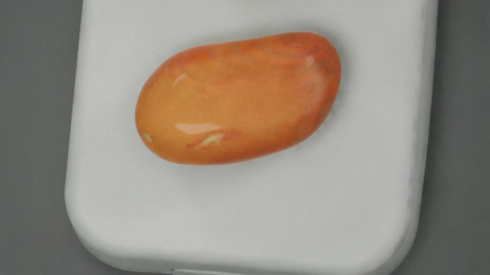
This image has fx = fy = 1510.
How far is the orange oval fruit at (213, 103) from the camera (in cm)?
75.5
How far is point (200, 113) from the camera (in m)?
0.74
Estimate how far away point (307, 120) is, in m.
0.74
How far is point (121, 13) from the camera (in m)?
0.81
